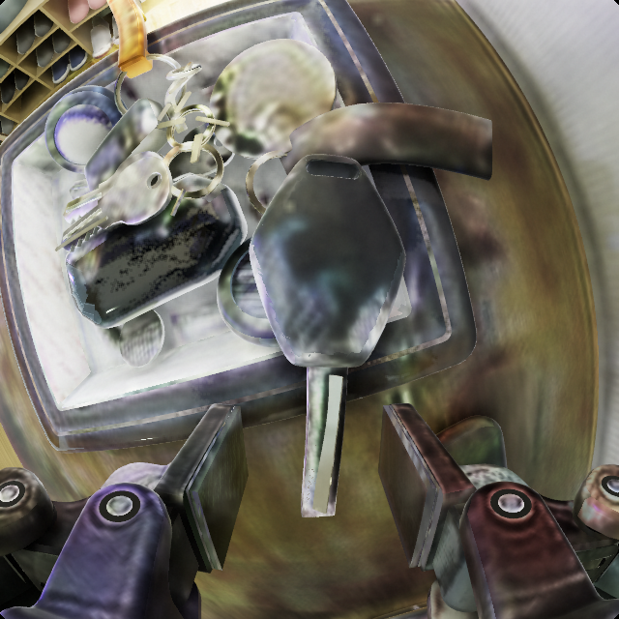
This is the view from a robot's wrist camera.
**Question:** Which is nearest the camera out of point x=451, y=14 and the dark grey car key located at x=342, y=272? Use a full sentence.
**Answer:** In this photo, of point x=451, y=14 and the dark grey car key located at x=342, y=272, the one closer to the camera is the dark grey car key located at x=342, y=272.

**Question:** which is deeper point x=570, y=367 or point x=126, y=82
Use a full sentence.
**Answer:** When point x=570, y=367 and point x=126, y=82 are compared by camera distance, the farther is point x=570, y=367.

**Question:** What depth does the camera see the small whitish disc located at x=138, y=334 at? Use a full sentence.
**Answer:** Relative to the camera, the small whitish disc located at x=138, y=334 sits at a depth of 0.09 m.

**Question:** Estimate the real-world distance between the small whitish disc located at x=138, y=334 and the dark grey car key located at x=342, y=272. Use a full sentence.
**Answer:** The straight-line distance between the small whitish disc located at x=138, y=334 and the dark grey car key located at x=342, y=272 is 0.07 m.

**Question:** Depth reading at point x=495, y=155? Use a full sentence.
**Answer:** Looking through the camera, point x=495, y=155 is about 0.09 m away.

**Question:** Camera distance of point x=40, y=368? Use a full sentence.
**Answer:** In camera coordinates, point x=40, y=368 has a depth of 0.08 m.

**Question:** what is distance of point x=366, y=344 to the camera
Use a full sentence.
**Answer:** Along the camera's viewing axis, point x=366, y=344 is 0.06 m out.

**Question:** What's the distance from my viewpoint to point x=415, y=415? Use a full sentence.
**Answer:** In camera coordinates, point x=415, y=415 has a depth of 0.06 m.

